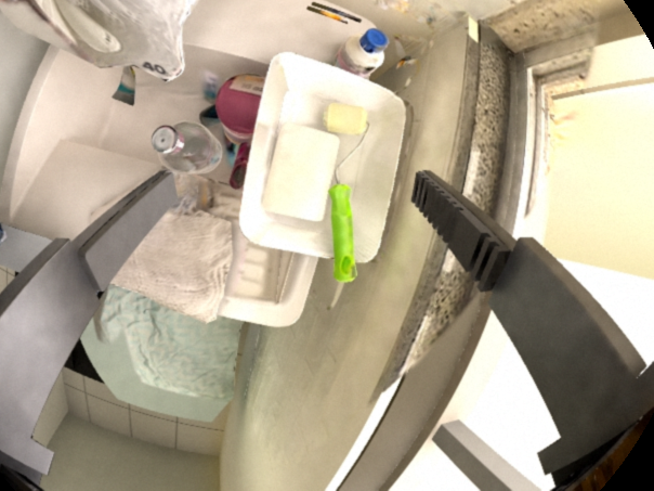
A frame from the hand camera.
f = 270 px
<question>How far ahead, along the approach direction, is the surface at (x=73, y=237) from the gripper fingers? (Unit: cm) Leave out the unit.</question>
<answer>14.9</answer>
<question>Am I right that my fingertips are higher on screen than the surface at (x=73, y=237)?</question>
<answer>yes</answer>
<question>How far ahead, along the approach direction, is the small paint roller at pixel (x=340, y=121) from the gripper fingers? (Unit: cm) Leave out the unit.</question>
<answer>22.7</answer>
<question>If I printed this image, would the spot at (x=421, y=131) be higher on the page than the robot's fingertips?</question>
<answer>yes</answer>
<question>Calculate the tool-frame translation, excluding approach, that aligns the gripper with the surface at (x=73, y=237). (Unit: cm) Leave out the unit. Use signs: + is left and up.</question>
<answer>(31.7, -11.5)</answer>
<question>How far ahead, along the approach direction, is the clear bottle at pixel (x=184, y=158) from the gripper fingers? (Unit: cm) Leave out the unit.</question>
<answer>21.4</answer>
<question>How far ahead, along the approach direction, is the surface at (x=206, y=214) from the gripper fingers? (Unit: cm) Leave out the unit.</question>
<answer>23.4</answer>
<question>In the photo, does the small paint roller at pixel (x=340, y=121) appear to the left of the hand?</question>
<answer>no</answer>
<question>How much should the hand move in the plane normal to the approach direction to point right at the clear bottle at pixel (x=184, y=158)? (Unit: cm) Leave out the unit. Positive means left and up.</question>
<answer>(13.9, -4.2)</answer>
